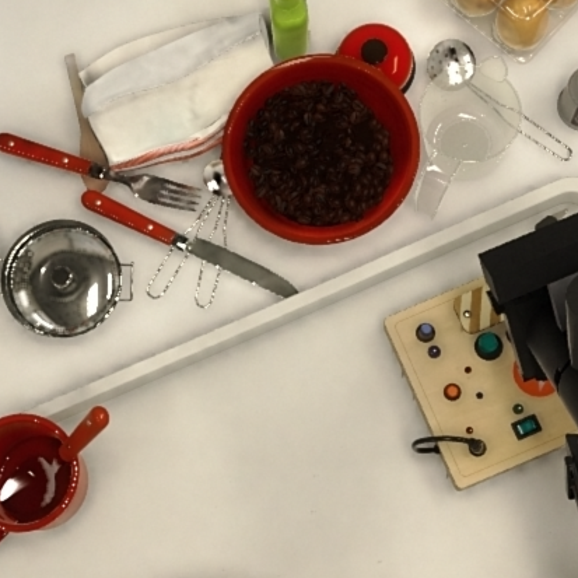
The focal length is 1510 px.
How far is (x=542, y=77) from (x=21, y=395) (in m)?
0.519

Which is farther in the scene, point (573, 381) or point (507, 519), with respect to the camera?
point (507, 519)

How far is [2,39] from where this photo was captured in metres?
1.335

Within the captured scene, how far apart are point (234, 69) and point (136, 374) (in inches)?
10.79

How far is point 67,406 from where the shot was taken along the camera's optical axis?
1234 millimetres

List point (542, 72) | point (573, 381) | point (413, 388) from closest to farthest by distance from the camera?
point (573, 381) → point (413, 388) → point (542, 72)

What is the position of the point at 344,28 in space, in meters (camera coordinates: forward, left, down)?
(1.319, -0.049, -0.227)

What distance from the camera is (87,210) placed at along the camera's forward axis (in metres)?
1.298

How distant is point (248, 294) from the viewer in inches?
50.21

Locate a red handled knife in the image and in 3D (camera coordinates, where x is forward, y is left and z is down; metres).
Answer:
(90, 196), at (1.288, 0.169, -0.079)

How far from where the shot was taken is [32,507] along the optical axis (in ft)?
4.024

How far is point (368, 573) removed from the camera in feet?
3.995

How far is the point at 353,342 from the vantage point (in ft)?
4.124

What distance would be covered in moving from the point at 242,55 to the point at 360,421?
1.077ft

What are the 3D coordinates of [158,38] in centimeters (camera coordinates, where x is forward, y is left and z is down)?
(131.9, 11.4, -21.9)

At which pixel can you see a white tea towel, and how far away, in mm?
[209,69], 1293 mm

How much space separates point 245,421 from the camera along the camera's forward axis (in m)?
1.248

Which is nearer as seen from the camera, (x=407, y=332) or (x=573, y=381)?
(x=573, y=381)

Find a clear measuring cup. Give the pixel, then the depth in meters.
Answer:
(463,95), 1.273 meters

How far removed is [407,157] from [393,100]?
0.165 feet
